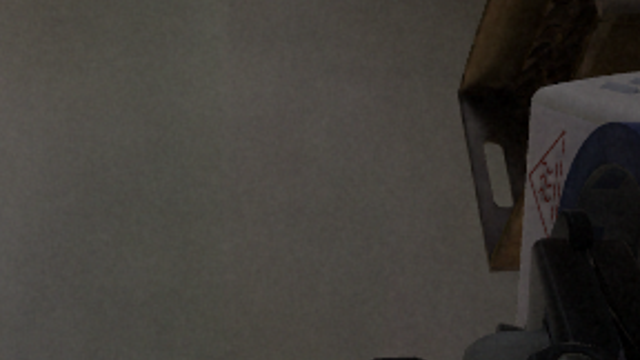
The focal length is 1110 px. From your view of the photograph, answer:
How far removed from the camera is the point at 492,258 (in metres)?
0.896

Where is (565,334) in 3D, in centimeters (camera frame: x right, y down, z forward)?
(3.1, 2.0, 13.9)

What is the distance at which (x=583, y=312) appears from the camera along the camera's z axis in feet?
0.470

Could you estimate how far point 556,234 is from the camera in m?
0.177

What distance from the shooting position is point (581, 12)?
915 millimetres

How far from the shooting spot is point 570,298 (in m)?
0.147

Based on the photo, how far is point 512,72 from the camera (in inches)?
38.42

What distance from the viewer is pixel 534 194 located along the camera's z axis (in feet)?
1.730

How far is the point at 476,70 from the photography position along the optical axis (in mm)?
973

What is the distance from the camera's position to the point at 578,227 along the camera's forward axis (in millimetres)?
164
